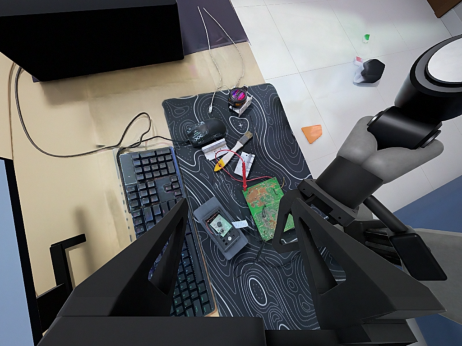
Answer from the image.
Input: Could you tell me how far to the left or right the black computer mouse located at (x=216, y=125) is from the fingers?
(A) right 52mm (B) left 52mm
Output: B
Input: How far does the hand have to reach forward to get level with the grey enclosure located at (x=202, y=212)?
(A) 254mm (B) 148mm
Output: B
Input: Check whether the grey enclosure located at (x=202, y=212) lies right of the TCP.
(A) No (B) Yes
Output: A
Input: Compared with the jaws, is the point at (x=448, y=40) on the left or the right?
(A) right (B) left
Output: A
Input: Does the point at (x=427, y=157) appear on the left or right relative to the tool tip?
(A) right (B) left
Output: A
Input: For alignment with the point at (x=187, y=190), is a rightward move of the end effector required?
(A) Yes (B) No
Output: B
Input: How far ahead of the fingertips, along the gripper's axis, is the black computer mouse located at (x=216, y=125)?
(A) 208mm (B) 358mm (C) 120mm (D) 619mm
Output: B
